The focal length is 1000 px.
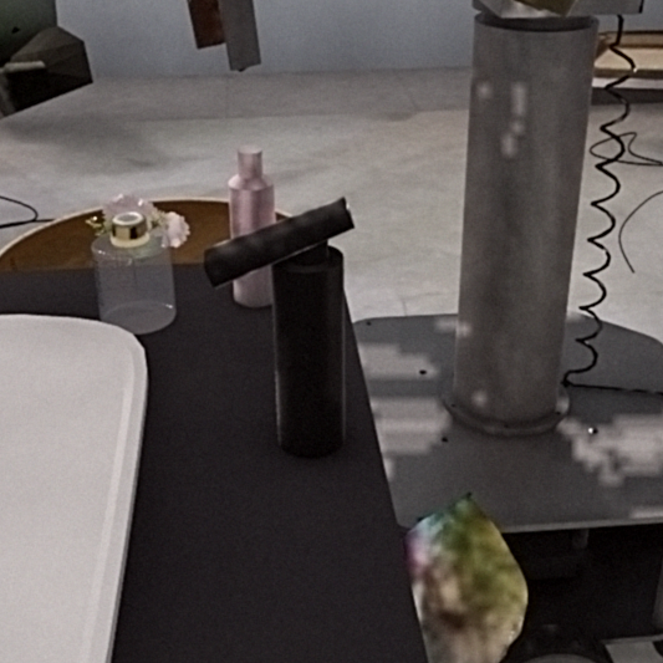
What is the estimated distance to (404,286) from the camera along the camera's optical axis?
2.706m

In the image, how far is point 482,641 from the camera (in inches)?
31.69

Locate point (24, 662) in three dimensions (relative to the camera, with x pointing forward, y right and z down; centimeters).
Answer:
(54.3, -16.4, 17.7)

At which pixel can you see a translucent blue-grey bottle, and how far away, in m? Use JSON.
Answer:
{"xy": [118, 265], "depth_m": 0.826}

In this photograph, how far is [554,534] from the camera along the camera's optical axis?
152.2cm

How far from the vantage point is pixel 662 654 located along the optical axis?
1.537 m

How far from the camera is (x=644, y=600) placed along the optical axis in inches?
57.35

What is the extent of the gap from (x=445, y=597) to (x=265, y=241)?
37.7 centimetres

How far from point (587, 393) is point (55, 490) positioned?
1.052 metres

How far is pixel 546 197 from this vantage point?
129.4 centimetres

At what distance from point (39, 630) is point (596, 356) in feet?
3.623

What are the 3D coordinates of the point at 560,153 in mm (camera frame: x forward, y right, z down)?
(1269, 292, -228)

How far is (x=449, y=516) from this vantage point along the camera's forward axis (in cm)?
93.2

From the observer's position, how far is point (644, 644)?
5.230 ft

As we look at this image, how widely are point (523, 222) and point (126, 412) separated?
72.5 cm
